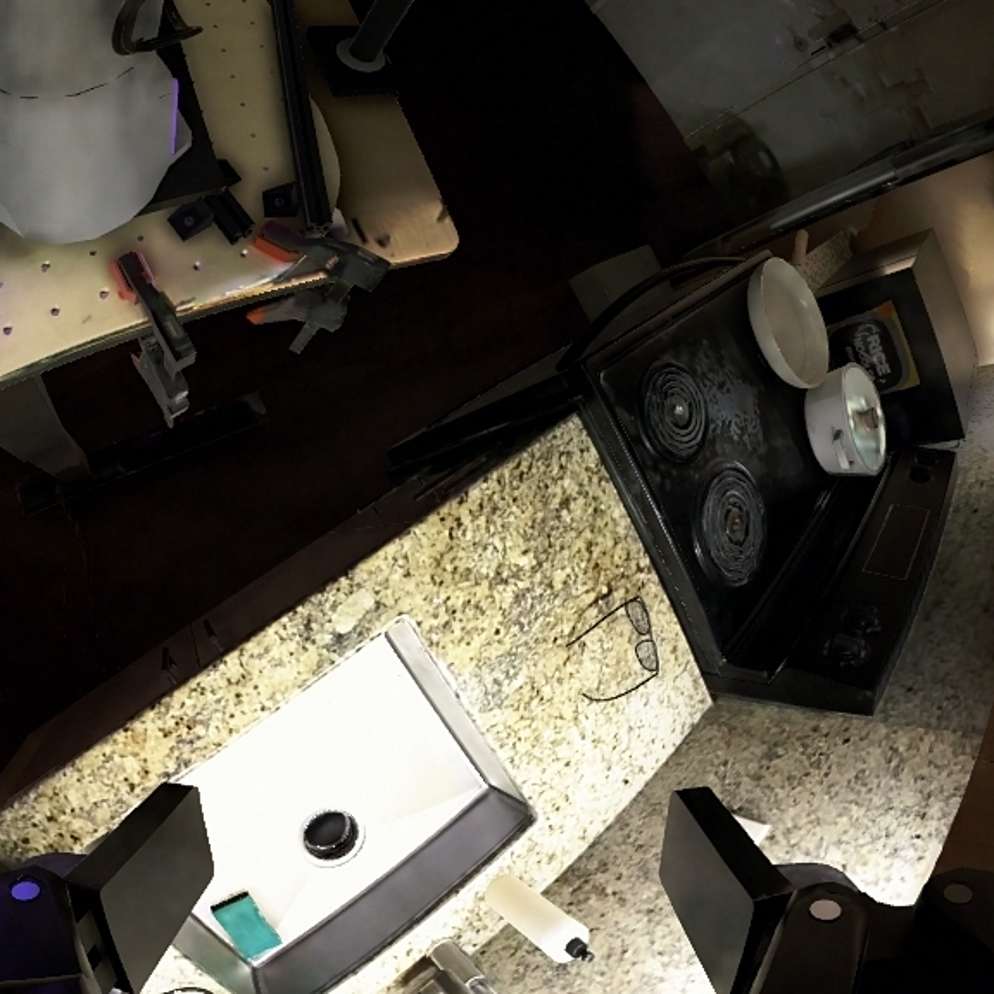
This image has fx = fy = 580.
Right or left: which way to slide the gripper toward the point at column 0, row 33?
left
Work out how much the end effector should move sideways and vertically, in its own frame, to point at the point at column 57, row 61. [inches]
left: 7.5 inches; up: 10.9 inches
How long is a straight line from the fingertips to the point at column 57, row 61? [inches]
13.5 inches
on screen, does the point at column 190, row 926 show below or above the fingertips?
below
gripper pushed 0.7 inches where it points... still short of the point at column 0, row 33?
yes
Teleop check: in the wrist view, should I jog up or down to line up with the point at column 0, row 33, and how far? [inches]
up: 11.1 inches
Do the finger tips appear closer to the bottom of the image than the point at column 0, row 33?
yes
